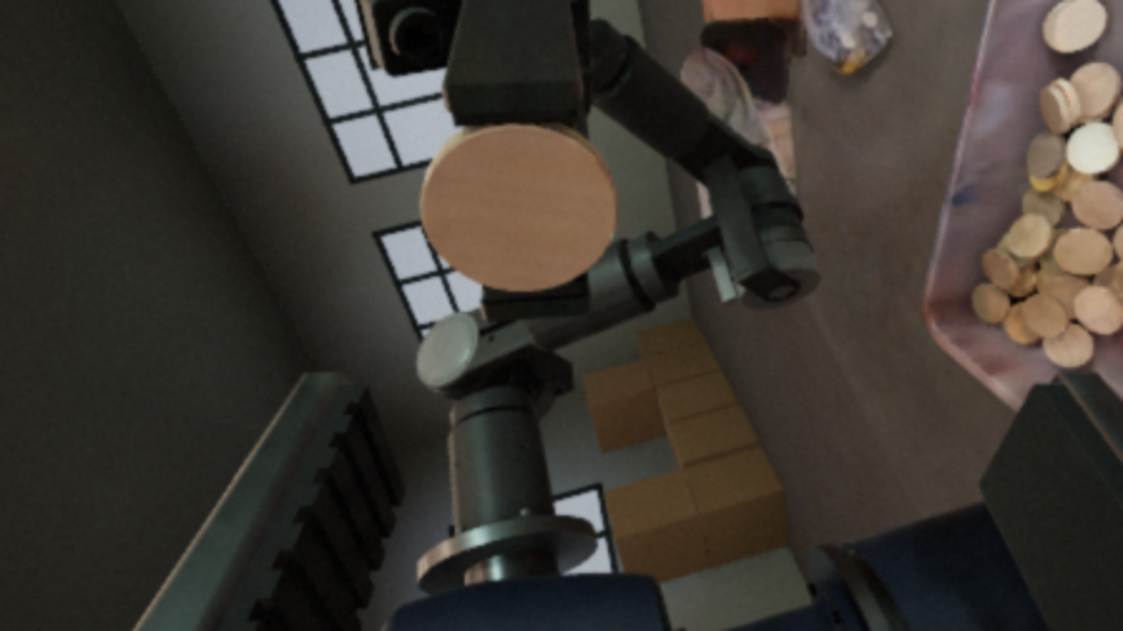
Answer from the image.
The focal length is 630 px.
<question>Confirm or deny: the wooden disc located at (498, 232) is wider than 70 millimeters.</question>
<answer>nope</answer>
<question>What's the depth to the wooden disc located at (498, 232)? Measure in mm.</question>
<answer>114 millimeters</answer>
